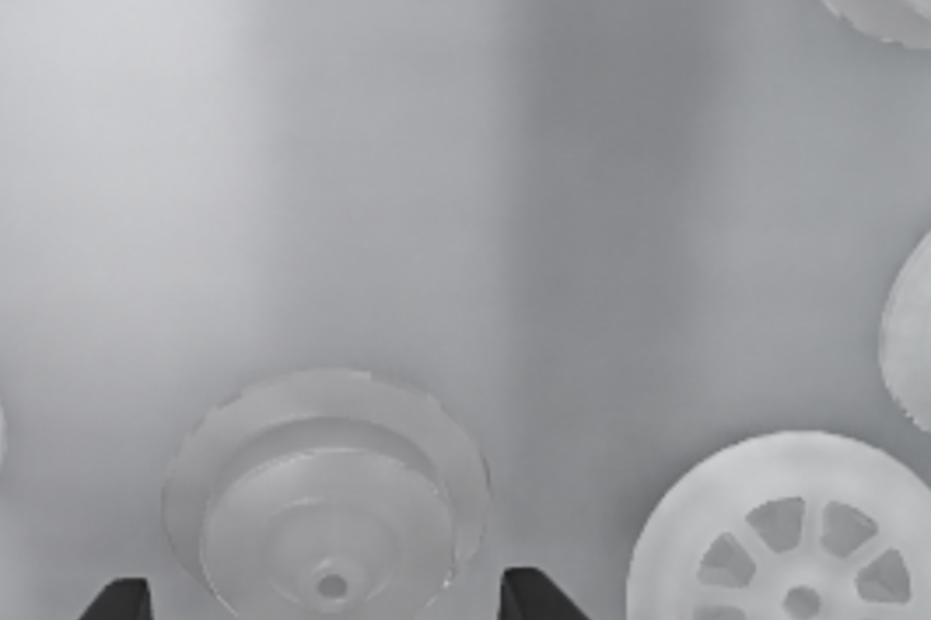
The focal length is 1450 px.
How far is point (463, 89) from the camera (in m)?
0.105
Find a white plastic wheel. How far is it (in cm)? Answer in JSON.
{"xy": [295, 499], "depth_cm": 11.6}
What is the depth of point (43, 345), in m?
0.116
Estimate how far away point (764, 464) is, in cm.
11.9
